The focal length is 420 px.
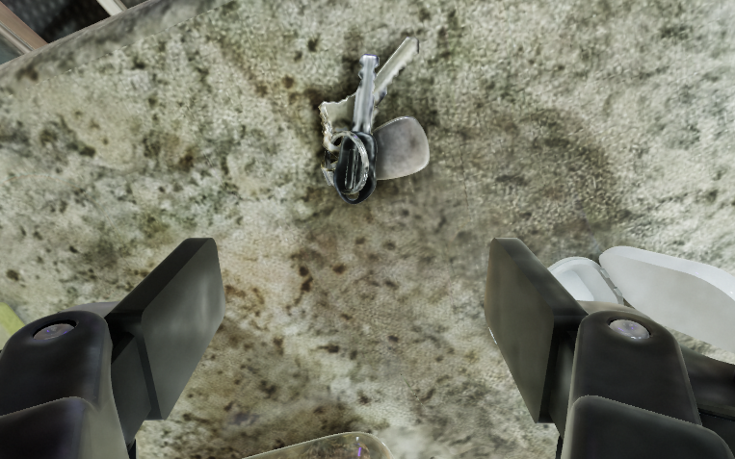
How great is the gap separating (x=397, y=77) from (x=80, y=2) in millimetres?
1214

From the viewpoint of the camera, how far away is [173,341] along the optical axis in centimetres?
7.8

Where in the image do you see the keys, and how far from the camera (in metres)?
[382, 154], 0.185 metres

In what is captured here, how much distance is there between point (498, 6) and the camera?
0.17 meters

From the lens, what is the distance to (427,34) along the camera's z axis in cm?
17.1

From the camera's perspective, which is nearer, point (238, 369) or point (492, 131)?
point (492, 131)

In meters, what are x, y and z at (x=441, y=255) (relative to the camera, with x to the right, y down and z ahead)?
(0.036, 0.013, 0.207)

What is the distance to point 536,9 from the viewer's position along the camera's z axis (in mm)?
168

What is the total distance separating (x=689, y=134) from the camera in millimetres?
186

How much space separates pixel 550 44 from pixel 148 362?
0.590 ft

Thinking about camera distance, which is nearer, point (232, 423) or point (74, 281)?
point (74, 281)

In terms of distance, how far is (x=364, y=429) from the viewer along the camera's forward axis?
0.25 meters

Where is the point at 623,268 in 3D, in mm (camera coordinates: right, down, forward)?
(110, 17, 181)

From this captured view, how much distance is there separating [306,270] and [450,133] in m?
0.10

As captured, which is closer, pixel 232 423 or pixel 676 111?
pixel 676 111

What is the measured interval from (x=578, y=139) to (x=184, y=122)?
0.17 m

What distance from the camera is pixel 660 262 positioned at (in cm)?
15.9

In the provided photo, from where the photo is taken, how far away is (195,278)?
8.9 centimetres
